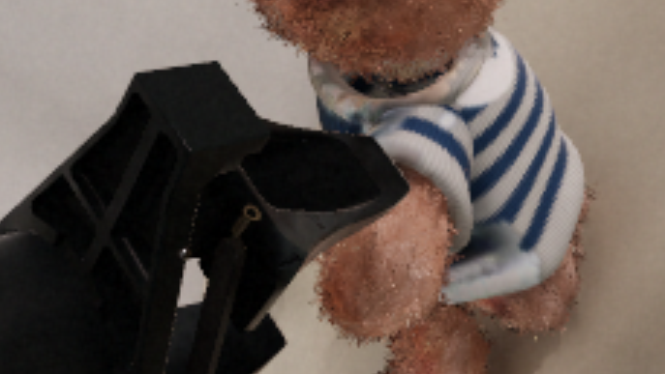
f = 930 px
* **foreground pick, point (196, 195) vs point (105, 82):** Point (196, 195)
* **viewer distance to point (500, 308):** 34 cm
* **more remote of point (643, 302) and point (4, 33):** Point (4, 33)
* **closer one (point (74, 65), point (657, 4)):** Point (657, 4)
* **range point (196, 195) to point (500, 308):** 20 cm
